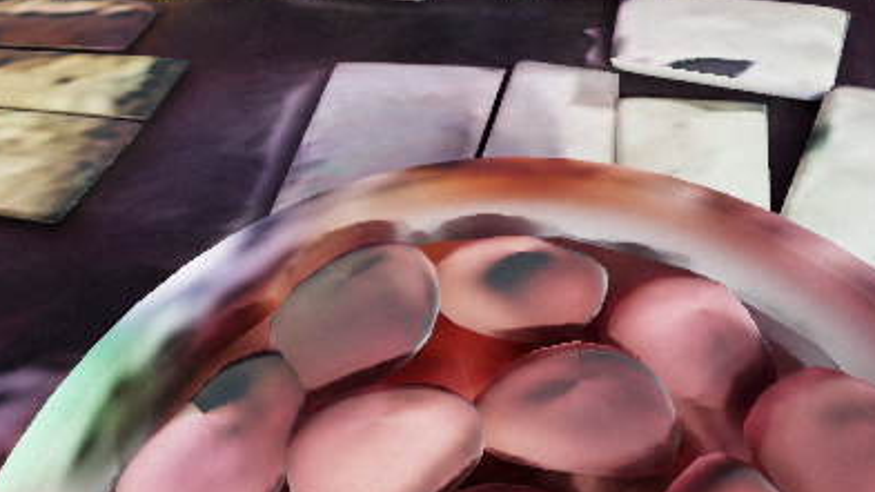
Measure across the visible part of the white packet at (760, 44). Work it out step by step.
Actual span ≈ 14.4 cm
Edges: (614, 24), (839, 56)
Span in the image = √((839 - 614)² + (56 - 24)²) = 227 px
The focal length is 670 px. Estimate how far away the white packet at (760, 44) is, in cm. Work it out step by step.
Distance = focal length × actual span / span in the image = 670 × 14.4 / 227 = 42.5 cm
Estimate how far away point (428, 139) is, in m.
0.409
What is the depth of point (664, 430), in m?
0.170
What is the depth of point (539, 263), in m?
0.199
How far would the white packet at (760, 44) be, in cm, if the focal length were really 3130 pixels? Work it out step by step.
Distance = focal length × actual span / span in the image = 3130 × 14.4 / 227 = 198.6 cm
